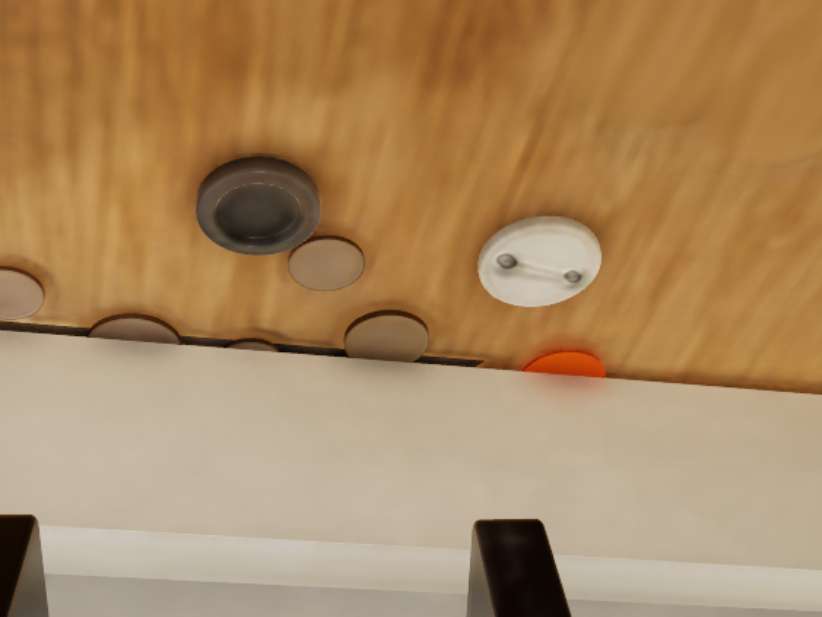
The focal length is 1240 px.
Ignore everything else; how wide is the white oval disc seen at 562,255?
0.028 meters.
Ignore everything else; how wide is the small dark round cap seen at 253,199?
0.027 meters.
